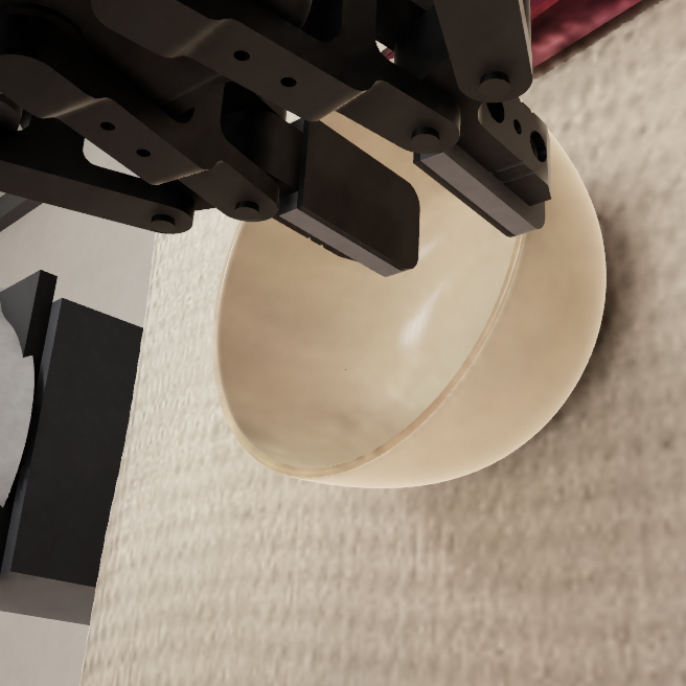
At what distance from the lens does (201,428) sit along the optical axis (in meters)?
0.420

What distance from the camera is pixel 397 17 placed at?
18.8cm

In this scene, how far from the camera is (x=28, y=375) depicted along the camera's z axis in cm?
53.8

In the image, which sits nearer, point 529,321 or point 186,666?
point 529,321

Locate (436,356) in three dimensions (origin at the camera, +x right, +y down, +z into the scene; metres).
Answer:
(0.028, 0.004, 0.327)

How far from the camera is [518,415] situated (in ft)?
0.836

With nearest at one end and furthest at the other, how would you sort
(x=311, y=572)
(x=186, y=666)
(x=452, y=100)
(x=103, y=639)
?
(x=452, y=100)
(x=311, y=572)
(x=186, y=666)
(x=103, y=639)

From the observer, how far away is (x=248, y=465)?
390 millimetres

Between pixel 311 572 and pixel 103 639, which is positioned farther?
pixel 103 639

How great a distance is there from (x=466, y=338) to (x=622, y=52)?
0.096 m

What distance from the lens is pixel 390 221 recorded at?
236 millimetres

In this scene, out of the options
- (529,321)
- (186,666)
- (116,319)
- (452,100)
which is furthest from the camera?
(116,319)

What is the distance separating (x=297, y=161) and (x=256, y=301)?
0.111 meters

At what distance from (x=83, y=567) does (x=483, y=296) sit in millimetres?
296

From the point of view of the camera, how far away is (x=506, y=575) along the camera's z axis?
0.289 m

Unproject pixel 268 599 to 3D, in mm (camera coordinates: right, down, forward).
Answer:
(-25, 85, 359)

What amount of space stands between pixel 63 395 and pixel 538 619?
331mm

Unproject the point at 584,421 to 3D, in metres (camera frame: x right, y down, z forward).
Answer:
(0.064, 0.021, 0.286)

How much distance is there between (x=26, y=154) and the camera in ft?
0.673

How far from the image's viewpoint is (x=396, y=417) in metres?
0.321

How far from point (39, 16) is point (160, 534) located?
0.931 ft

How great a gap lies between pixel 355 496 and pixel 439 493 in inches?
1.44

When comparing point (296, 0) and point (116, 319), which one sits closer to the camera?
point (296, 0)
